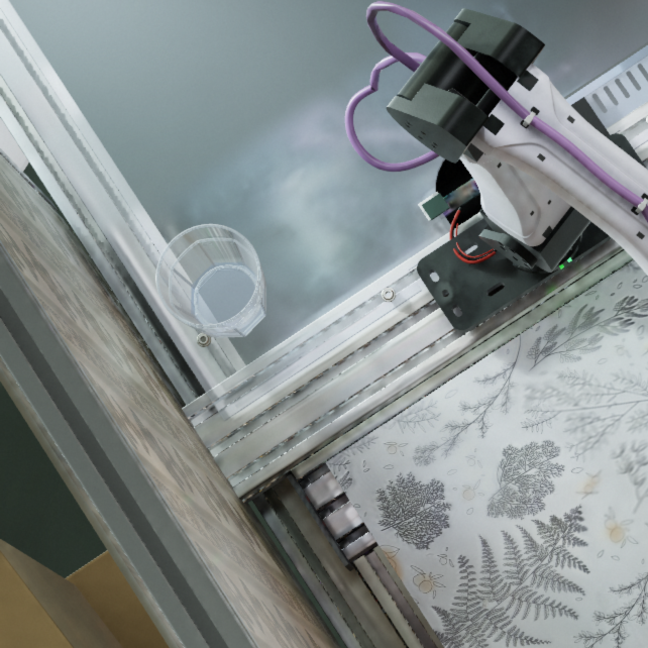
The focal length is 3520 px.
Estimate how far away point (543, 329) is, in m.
2.843
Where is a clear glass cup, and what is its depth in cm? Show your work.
Pixel: (194, 285)
Edge pixels: (210, 224), (210, 336)
Apparent size = 336 - 224 = 112 px
Real size ≈ 8.9 cm
Distance = focal length · real size / apparent size = 3520 · 8.9 / 112 = 279.7 cm
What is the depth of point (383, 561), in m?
2.838
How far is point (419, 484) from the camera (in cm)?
283.3
